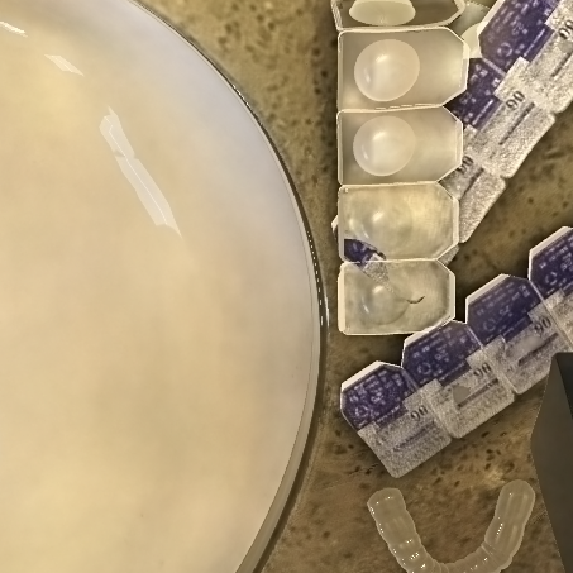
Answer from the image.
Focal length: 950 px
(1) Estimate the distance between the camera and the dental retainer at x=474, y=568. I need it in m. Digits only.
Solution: 0.398
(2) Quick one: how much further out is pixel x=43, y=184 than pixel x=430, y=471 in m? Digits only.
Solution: 0.084
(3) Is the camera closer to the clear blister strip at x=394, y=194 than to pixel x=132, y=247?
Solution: yep
